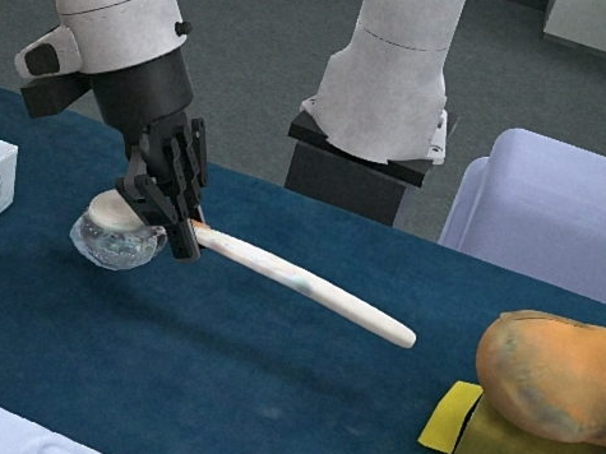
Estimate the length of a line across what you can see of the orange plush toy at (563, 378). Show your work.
Actual size ≈ 9.1 cm
Endpoints: (551, 439), (576, 321)
Apparent size = √((576 − 551)² + (439 − 321)²) = 121 px
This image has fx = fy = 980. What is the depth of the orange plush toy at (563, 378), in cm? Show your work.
Depth = focal length × actual size / apparent size = 980 × 9.1 / 121 = 73.7 cm
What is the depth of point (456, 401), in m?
0.812
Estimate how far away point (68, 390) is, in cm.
73.4
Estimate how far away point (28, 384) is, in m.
0.731
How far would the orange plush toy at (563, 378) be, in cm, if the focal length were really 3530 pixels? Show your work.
Depth = focal length × actual size / apparent size = 3530 × 9.1 / 121 = 265.5 cm
